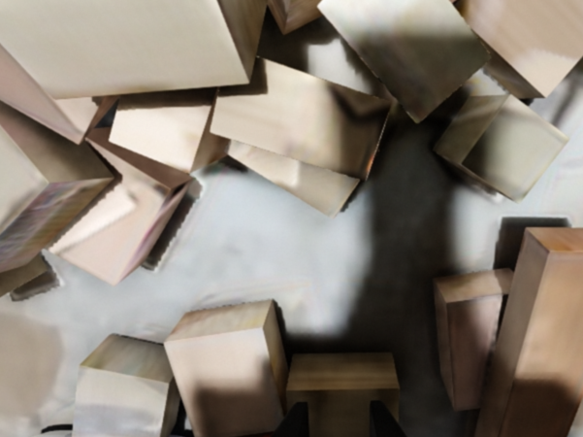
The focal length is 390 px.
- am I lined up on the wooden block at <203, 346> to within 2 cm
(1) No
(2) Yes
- 1
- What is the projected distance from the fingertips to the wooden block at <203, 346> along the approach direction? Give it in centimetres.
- 0.5 cm
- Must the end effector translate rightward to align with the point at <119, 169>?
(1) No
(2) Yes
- 1
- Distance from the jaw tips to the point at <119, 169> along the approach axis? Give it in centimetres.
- 0.6 cm
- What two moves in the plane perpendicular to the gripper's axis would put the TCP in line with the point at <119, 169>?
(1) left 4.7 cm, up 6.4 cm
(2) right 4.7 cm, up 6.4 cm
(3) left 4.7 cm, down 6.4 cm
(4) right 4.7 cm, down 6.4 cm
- 1
